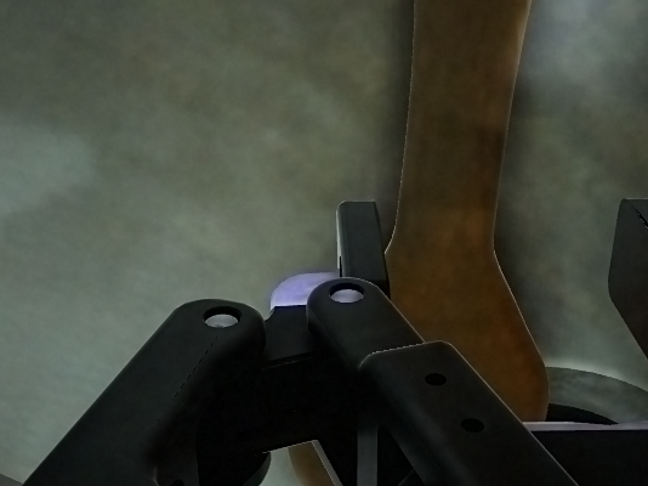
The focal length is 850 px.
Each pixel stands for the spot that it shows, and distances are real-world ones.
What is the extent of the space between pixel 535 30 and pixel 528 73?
0.034 ft

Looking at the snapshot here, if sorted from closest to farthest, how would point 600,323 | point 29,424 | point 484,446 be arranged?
point 484,446 → point 600,323 → point 29,424

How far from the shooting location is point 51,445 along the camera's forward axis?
0.297 meters

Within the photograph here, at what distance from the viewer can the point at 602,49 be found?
18.7 cm

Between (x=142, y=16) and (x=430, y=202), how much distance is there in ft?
0.255

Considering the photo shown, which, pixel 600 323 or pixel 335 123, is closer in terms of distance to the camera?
pixel 335 123

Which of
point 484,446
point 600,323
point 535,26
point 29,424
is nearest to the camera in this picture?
point 484,446

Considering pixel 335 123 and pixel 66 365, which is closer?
pixel 335 123

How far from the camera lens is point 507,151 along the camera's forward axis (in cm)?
20.6

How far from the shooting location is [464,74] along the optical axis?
173 millimetres

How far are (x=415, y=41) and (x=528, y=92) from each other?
0.038 meters

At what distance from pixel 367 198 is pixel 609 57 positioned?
0.068 meters

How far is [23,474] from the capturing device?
0.307 metres

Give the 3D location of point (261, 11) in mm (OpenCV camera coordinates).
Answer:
(-14, -52, 190)

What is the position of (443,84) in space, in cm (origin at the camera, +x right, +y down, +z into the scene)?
(2.5, -3.3, 17.5)

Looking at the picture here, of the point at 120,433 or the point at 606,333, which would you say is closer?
the point at 120,433

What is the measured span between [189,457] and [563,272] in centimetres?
14.9

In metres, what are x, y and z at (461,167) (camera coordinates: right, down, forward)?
(0.030, -0.017, 0.186)

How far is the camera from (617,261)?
17.0 centimetres

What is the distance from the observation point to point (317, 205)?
222 millimetres

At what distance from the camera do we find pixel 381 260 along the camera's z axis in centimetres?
14.1

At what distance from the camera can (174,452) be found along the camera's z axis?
0.325 ft
